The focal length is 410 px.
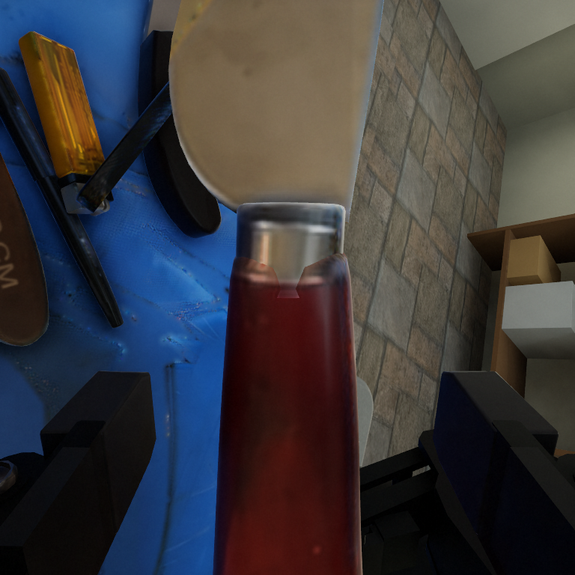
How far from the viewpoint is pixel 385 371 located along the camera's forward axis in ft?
4.40

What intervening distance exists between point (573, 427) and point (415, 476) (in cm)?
181.2

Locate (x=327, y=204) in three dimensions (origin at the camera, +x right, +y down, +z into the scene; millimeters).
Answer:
(6, -12, 60)

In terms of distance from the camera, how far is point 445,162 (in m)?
1.83

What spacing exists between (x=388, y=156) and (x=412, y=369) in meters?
0.78

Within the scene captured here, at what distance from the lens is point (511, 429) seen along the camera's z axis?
54 millimetres

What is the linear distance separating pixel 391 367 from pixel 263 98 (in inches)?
54.55

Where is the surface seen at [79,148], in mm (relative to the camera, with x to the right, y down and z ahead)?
(-97, -65, 191)

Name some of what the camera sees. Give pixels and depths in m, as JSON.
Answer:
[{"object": "black pen", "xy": [76, 242], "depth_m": 0.193}, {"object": "black thread snipper", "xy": [117, 166], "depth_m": 0.179}, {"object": "yellow lighter", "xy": [53, 93], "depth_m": 0.184}, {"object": "red handled knife", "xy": [266, 162], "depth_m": 0.066}]

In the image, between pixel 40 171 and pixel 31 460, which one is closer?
pixel 31 460

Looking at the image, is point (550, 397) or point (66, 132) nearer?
point (66, 132)

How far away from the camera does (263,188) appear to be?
0.07 metres

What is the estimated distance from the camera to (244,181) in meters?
0.07

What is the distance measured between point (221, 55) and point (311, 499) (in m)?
0.07

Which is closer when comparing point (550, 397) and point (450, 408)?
point (450, 408)

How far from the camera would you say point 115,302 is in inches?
8.04

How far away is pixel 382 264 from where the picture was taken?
4.575 ft

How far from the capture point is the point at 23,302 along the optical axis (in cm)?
17.2
